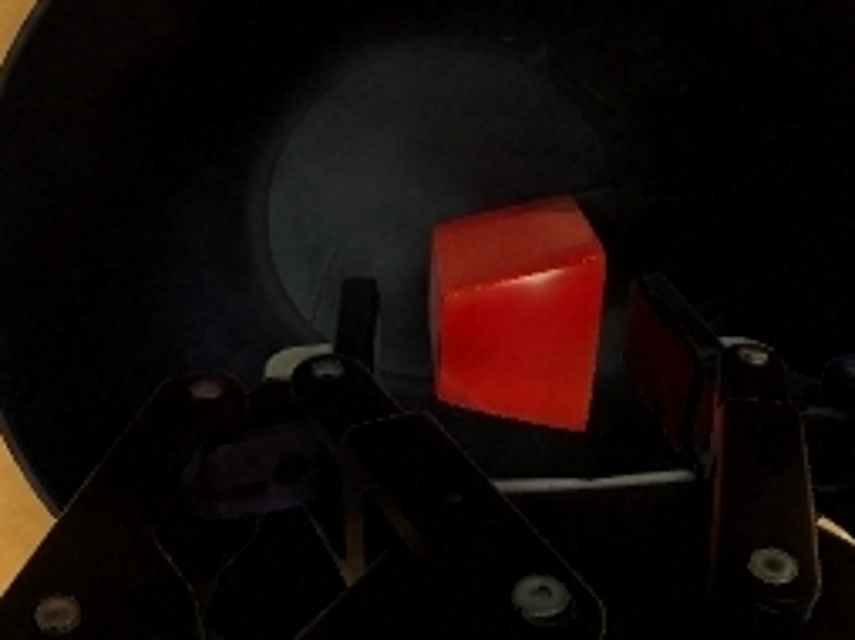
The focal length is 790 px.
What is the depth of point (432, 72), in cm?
16.7
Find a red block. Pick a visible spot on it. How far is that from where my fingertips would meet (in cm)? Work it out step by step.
Where the fingertips would meet: pixel (501, 309), depth ≈ 17.2 cm
Red block: pixel (530, 365), depth ≈ 15.1 cm
Forward = object depth − fingertip depth = 15.1 − 17.2 = -2.1 cm
Right of the fingertips ≈ 0.4 cm
Down from the fingertips ≈ 1.0 cm
Straight-line distance = √(forward² + right² + down²) = √((-2.1)² + 0.4² + 1.0²) = 2.4 cm
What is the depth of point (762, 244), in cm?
16.7
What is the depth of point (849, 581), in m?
0.078
